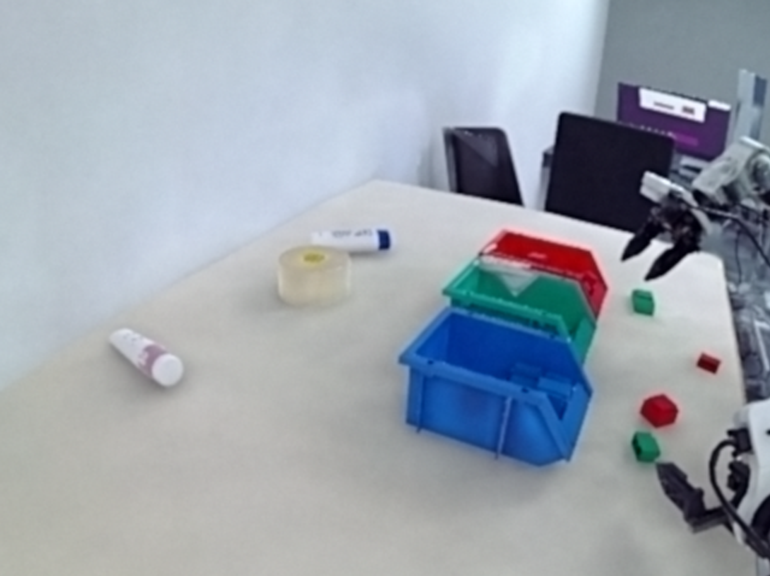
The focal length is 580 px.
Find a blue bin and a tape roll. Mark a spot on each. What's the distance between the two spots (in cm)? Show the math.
Blue bin: pixel (445, 385), depth ≈ 53.1 cm
Tape roll: pixel (298, 279), depth ≈ 74.5 cm
Difference in the image plane ≈ 22.9 cm
Depth difference = 74.5 - 53.1 = 21.4 cm
Distance = sqrt(difference in the image plane^2 + depth difference^2) = sqrt(22.9^2 + 21.4^2) = 31.3 cm
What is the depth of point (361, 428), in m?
0.57
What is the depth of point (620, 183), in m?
1.91
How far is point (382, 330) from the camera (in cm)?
72.7
